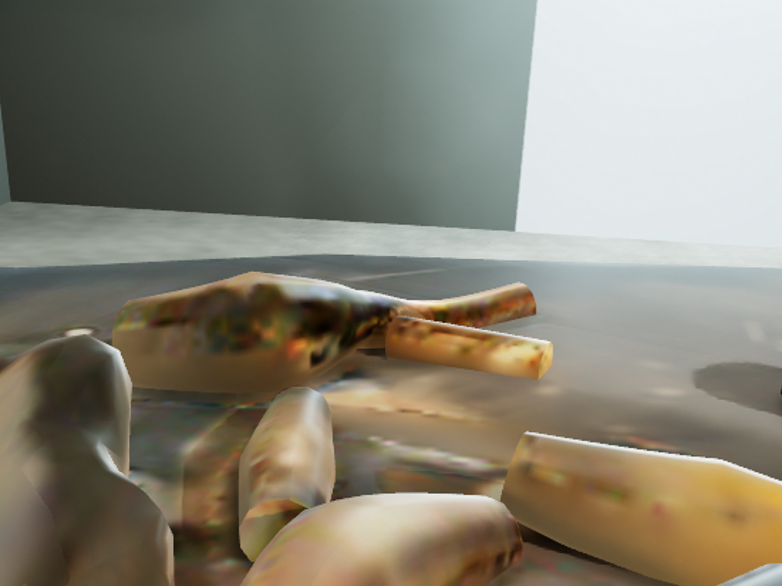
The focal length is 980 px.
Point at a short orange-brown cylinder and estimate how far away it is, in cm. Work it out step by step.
Position in the image: (488, 356)
Edge pixels: (387, 335), (551, 360)
Apparent size = √((551 - 387)² + (360 - 335)²) = 166 px
Real size ≈ 3.1 cm
Depth = focal length · real size / apparent size = 980 · 3.1 / 166 = 18.3 cm
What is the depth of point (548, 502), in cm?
12.1
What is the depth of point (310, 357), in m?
0.18
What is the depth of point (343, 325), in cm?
18.3
